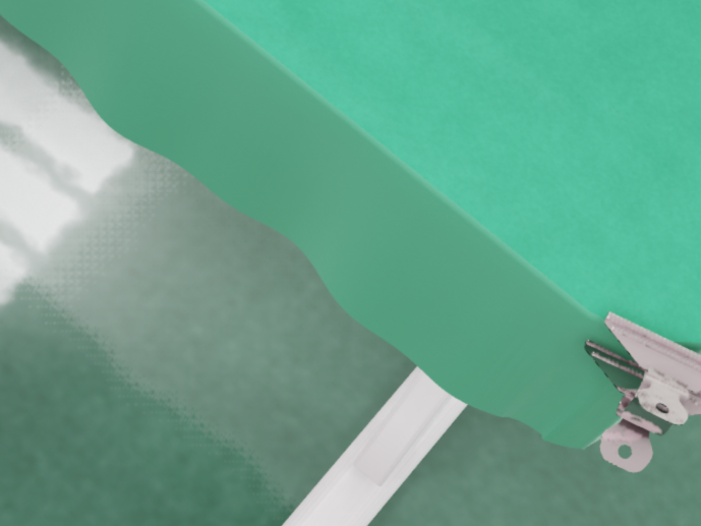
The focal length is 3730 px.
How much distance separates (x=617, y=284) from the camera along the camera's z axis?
2.044 metres

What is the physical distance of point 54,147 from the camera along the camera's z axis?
285.6 centimetres

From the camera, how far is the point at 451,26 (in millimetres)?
2092

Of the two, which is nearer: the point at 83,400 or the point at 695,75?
the point at 695,75

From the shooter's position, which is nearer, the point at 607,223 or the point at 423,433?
the point at 607,223

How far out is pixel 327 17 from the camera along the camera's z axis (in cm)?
206.8

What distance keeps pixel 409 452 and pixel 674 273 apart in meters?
0.739

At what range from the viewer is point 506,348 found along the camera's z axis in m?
2.100

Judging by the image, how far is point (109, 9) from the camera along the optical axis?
2.108 meters

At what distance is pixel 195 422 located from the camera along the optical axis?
277.9 centimetres

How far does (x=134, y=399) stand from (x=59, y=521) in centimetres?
12.1

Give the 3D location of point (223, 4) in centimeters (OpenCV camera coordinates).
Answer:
(-7.0, -14.2, 205.0)

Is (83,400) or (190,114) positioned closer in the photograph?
(190,114)

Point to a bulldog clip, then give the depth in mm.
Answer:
[663, 388], 2011 mm

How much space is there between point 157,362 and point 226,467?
96 mm

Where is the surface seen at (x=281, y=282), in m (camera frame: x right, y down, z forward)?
(-0.053, 0.015, 2.863)

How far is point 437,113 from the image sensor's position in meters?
2.061

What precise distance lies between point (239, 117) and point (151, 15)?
7.8 centimetres
